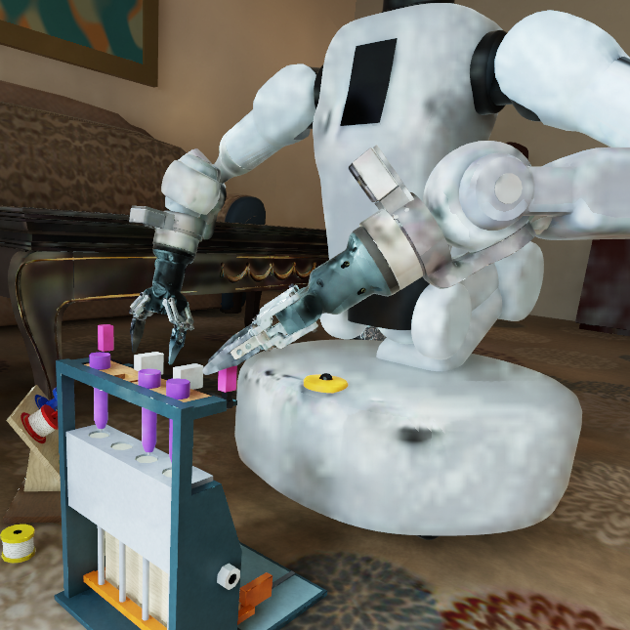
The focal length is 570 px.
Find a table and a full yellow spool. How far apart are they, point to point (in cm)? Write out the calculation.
Table: at (2, 264), depth ≈ 129.1 cm
Full yellow spool: at (14, 540), depth ≈ 82.7 cm
Difference in the image plane ≈ 55.5 cm
Depth difference = 129.1 - 82.7 = 46.4 cm
Straight-line distance = sqrt(difference in the image plane^2 + depth difference^2) = sqrt(55.5^2 + 46.4^2) = 72.3 cm
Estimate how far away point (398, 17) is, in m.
0.794
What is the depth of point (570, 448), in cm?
93.8
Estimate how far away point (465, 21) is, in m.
0.758
